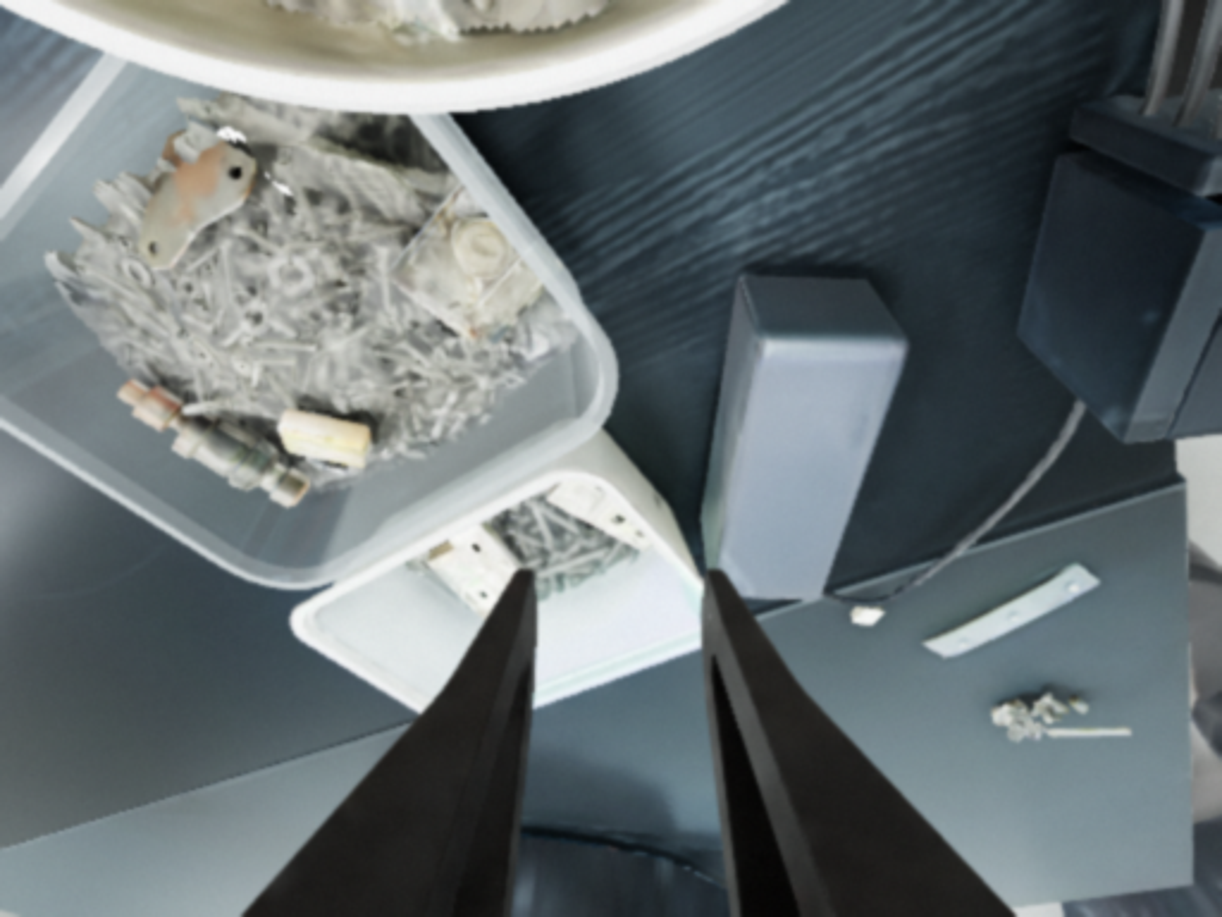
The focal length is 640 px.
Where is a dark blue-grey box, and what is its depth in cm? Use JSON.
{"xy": [764, 517], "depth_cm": 24.6}
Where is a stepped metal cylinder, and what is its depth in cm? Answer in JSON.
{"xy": [206, 435], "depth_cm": 25.4}
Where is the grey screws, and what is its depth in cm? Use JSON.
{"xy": [404, 416], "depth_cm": 25.3}
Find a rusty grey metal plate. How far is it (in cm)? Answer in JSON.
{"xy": [177, 194], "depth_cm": 20.0}
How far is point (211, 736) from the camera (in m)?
0.472
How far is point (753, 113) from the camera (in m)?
0.204
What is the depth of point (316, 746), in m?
0.477
